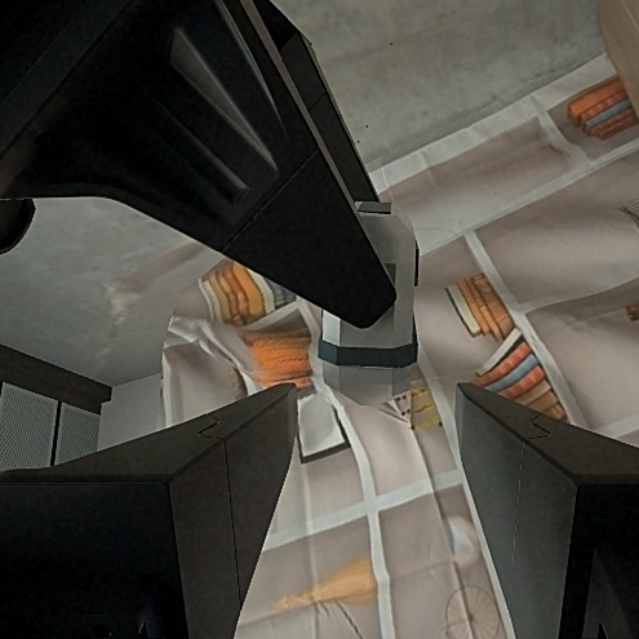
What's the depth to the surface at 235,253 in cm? Around 12.4 centimeters
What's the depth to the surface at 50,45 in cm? Around 9.5 centimeters
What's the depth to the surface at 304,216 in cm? Around 12.2 centimeters
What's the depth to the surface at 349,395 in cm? Around 14.8 centimeters
